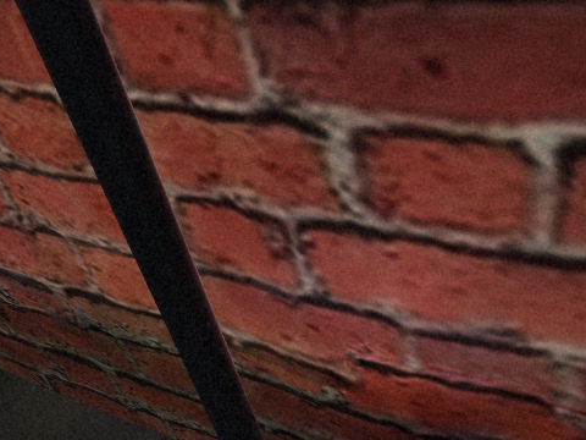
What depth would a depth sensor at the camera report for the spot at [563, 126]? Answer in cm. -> 30.4 cm
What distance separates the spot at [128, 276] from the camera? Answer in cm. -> 57.4 cm
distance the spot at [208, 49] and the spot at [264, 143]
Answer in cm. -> 6.0 cm
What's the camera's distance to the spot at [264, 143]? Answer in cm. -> 39.6 cm
